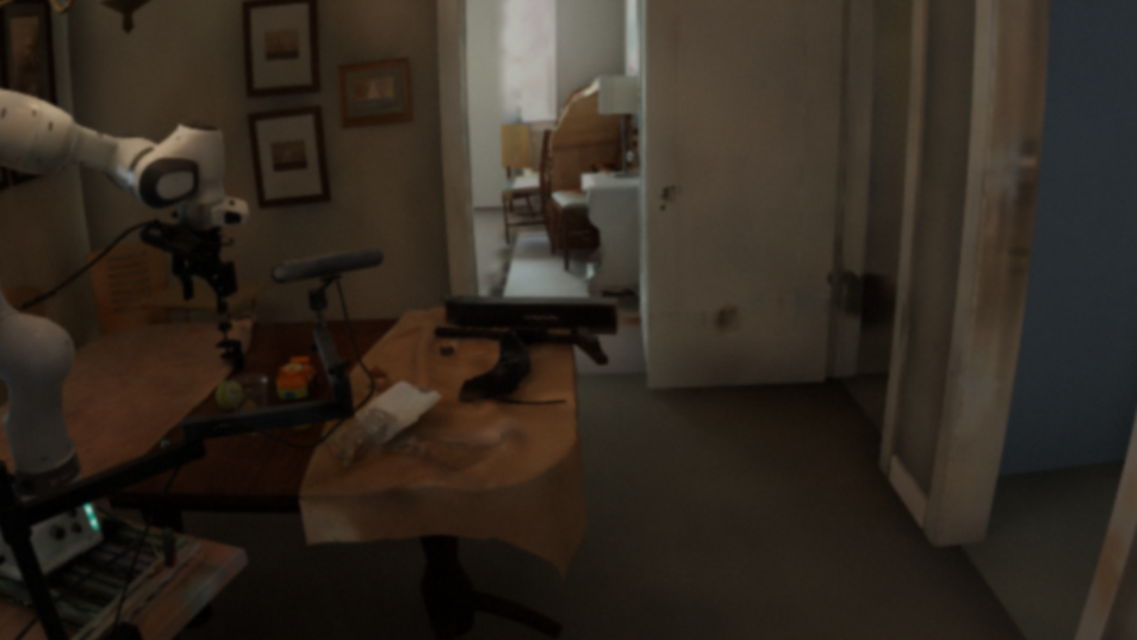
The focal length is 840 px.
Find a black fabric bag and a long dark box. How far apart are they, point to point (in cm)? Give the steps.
Black fabric bag: pixel (484, 384), depth ≈ 172.0 cm
Long dark box: pixel (535, 309), depth ≈ 217.3 cm
Offset in the image plane ≈ 16.2 cm
Depth offset = 217.3 - 172.0 = 45.3 cm
Total distance = sqrt(offset in the image plane^2 + depth offset^2) = sqrt(16.2^2 + 45.3^2) = 48.1 cm
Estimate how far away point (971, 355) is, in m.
2.276
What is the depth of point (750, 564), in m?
2.430
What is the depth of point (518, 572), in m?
2.381
